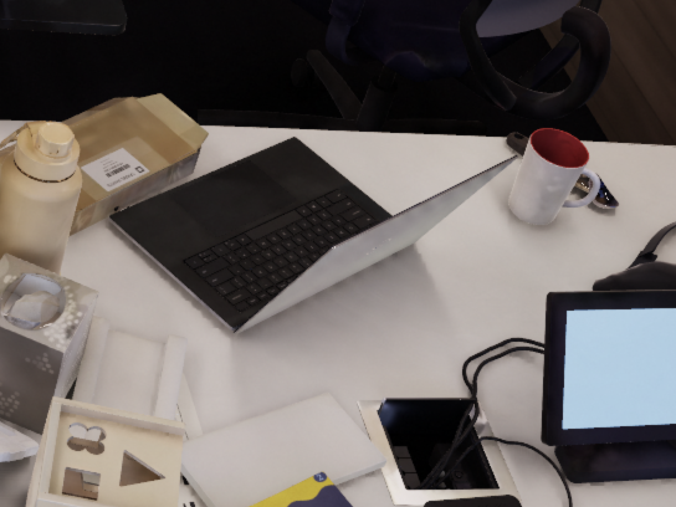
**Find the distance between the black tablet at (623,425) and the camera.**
approx. 7.1 ft

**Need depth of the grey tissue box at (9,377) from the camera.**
approx. 6.4 ft

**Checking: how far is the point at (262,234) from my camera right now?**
approx. 7.6 ft

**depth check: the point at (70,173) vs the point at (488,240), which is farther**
the point at (488,240)

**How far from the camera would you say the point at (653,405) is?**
approx. 7.1 ft

